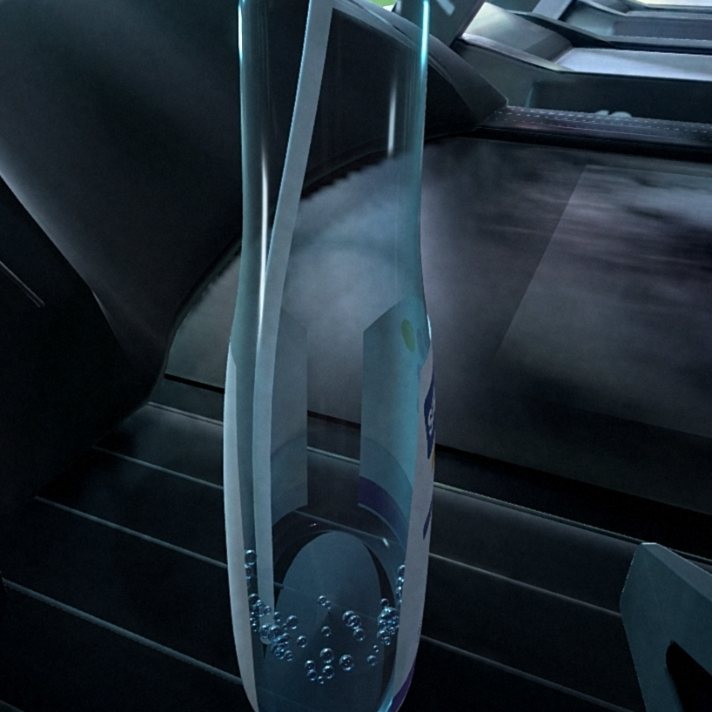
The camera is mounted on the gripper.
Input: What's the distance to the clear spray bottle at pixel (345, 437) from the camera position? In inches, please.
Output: 4.9 in.
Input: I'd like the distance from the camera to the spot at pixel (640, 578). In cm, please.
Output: 10.6 cm.
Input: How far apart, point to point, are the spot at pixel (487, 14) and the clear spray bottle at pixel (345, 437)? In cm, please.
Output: 188.2 cm.
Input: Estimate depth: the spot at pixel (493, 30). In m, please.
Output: 1.624 m.
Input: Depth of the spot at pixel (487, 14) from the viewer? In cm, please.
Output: 176.8 cm.
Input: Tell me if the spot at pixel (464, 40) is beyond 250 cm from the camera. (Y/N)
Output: N.
